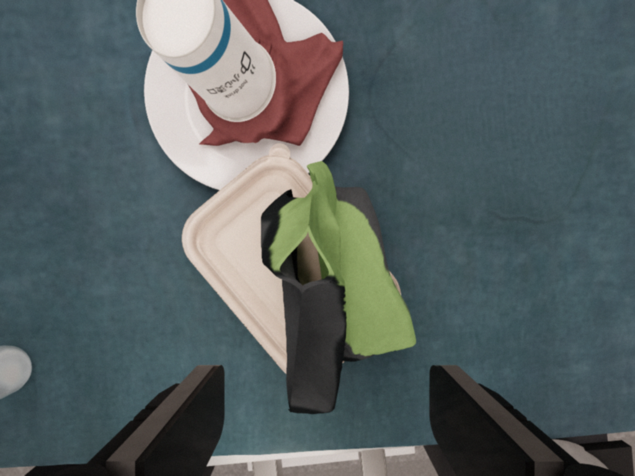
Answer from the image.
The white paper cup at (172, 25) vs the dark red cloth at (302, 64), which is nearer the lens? the white paper cup
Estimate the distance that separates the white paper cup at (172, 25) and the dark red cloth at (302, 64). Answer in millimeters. 122 mm
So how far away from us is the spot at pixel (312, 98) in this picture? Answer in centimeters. 26.2 cm
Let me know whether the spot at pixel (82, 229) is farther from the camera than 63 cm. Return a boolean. false
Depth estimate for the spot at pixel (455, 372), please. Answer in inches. 2.9 in
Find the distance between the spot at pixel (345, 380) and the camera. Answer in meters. 0.279 m
